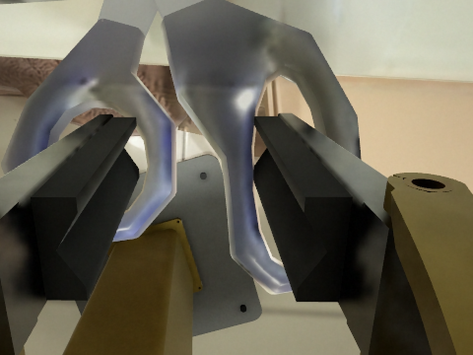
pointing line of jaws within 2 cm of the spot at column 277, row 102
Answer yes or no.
no
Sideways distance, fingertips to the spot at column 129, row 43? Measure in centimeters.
2.2 left
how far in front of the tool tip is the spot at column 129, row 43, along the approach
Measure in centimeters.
1.1
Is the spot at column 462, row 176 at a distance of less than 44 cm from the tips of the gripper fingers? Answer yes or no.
yes
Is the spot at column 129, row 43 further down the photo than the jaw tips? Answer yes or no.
no
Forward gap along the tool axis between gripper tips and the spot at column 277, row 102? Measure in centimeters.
12.1
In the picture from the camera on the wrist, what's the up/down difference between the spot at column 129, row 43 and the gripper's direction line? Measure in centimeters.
3.1 up
